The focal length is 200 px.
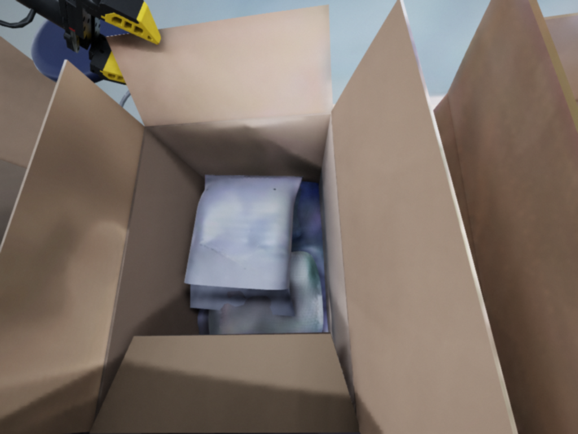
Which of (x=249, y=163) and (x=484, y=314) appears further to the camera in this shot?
(x=249, y=163)

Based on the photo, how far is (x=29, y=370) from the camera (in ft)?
0.798

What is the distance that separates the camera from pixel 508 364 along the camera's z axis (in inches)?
9.24

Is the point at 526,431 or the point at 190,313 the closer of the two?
the point at 526,431

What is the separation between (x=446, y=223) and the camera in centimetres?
15.6

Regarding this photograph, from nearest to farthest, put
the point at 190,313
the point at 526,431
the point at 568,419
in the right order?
1. the point at 568,419
2. the point at 526,431
3. the point at 190,313

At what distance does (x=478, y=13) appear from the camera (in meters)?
1.006

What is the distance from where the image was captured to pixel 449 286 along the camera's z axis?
6.03 inches

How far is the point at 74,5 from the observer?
245 millimetres

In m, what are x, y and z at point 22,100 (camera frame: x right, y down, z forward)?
(-0.989, -0.432, 0.743)

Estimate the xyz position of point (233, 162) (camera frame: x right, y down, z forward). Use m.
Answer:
(-0.153, -0.150, 0.552)

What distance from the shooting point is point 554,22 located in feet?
0.829

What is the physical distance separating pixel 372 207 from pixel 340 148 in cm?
14.0

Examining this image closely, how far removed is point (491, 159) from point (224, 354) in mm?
434

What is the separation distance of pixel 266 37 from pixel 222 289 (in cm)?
53.2

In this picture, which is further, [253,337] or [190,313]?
[190,313]

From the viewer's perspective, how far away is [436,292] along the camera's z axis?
16.2 cm

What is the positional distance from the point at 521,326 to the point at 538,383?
0.155 feet

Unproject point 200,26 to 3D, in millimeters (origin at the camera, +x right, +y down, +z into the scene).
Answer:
(-139, -300, 316)

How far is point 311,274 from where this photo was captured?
20.90 inches

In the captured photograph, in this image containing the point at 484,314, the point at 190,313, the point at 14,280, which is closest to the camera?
the point at 484,314

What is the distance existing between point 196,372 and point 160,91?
1.566 feet

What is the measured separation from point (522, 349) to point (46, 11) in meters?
0.687
